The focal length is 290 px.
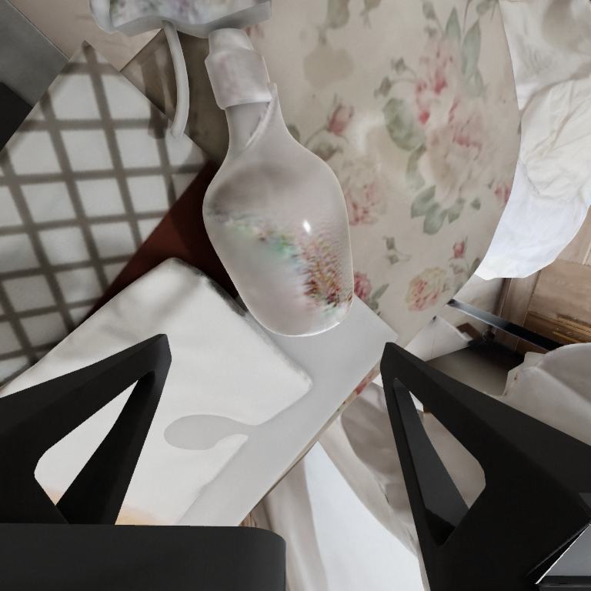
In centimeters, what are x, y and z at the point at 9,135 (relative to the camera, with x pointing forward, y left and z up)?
(64.8, 64.7, 36.3)

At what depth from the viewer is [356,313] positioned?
29.5cm

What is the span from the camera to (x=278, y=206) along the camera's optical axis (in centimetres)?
14.7

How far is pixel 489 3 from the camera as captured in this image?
0.763ft

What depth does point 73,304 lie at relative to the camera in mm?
191

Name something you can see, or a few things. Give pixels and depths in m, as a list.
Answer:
- long black bar (537, 340): 0.418 m
- spray bottle (262, 221): 0.149 m

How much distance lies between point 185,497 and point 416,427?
28.0 centimetres

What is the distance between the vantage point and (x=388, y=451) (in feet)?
1.431

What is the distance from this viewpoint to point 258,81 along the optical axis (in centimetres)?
14.3

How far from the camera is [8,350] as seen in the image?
0.186 meters

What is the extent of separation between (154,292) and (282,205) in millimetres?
114

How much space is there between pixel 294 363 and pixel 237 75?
0.227 m

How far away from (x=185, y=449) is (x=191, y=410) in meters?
0.048

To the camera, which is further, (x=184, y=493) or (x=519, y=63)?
(x=519, y=63)

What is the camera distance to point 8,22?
596 mm

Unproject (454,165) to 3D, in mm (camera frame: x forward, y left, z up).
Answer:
(280, -155, 127)

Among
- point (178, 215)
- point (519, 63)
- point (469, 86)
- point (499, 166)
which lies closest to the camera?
point (178, 215)

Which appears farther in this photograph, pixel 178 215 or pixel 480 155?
pixel 480 155
